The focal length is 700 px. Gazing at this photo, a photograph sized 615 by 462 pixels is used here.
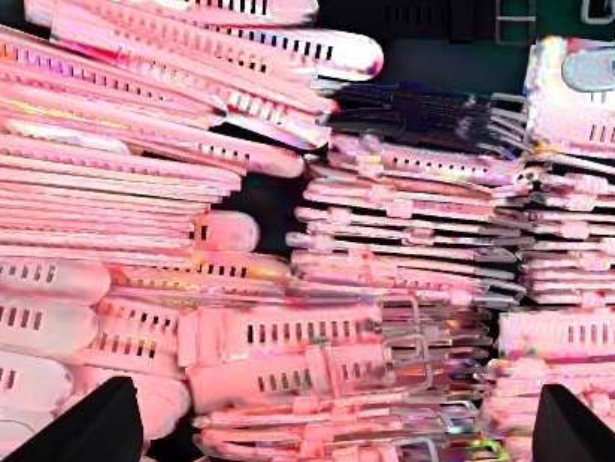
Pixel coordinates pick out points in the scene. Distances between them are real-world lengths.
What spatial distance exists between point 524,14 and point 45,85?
210 mm

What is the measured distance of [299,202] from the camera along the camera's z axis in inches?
12.19

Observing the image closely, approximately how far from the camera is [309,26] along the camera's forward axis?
0.29m

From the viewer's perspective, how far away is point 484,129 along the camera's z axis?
288 millimetres

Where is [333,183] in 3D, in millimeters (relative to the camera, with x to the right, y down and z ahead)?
(11, -21, 301)

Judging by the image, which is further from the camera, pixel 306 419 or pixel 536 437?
pixel 306 419

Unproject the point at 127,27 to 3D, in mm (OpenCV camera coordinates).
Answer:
(-74, -84, 290)

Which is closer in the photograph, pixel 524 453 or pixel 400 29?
pixel 524 453

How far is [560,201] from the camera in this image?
0.29 metres

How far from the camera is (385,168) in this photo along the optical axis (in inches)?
11.87

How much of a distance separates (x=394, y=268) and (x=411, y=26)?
0.11 m

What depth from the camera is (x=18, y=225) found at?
26.9cm

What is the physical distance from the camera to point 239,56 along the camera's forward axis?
0.30m

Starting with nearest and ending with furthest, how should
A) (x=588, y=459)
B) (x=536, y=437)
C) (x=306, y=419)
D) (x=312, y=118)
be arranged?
(x=588, y=459)
(x=536, y=437)
(x=306, y=419)
(x=312, y=118)

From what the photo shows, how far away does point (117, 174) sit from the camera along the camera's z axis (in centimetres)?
26.4

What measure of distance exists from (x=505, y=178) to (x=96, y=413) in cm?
23.6

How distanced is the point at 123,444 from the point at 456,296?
0.645 feet
